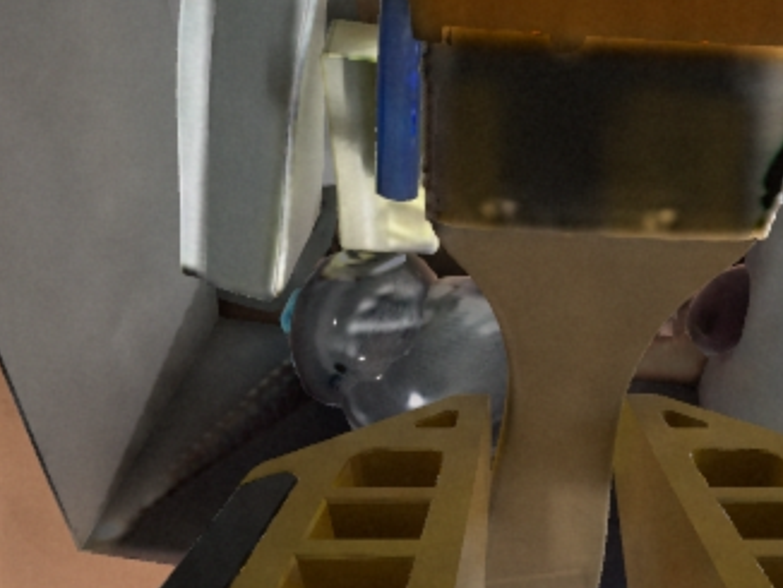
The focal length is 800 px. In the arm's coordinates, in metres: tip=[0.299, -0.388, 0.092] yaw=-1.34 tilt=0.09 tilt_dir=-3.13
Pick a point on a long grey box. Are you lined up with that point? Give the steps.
Long grey box: at (234, 32)
Where the gripper would land: (541, 51)
Offset right in the picture ≈ -0.073 m
Offset up in the picture ≈ 0.013 m
Picture right, in the arm's axes = (cos(yaw), sin(yaw)) = (cos(-1.34), sin(-1.34)) = (0.229, -0.973)
Picture up, in the arm's axes = (-sin(yaw), cos(yaw)) = (0.973, 0.229)
Move = offset right · picture right + offset up · picture up = -0.073 · (0.229, -0.973) + 0.013 · (0.973, 0.229) = (-0.004, 0.074) m
Target = tip + move = (0.299, -0.388) + (-0.004, 0.074) = (0.295, -0.314) m
Length of the move = √((-0.004)² + 0.074²) = 0.074 m
Lined up (within 0.02 m)? 0.074 ≥ 0.02, so no
